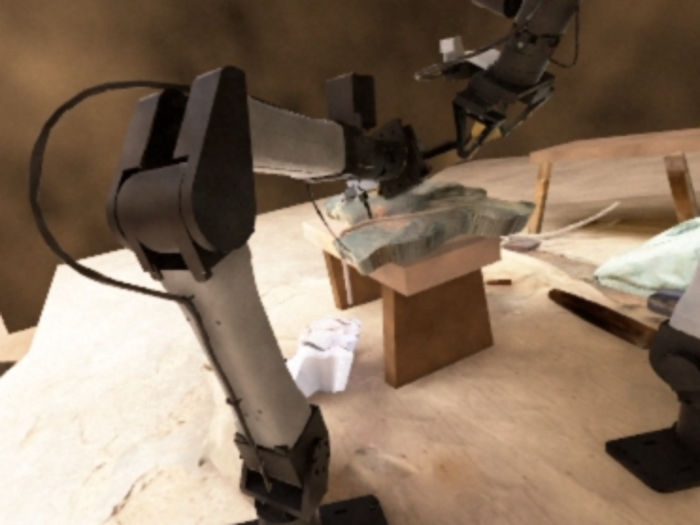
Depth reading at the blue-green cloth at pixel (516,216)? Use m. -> ~0.576 m
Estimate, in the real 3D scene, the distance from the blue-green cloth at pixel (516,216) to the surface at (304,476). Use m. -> ~0.421 m
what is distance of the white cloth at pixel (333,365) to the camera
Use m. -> ~0.621 m
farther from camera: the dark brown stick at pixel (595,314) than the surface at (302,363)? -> Yes
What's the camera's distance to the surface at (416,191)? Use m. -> ~0.771 m
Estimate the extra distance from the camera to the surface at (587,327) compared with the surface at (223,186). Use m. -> ~0.545 m
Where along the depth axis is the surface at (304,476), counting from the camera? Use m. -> ~0.362 m
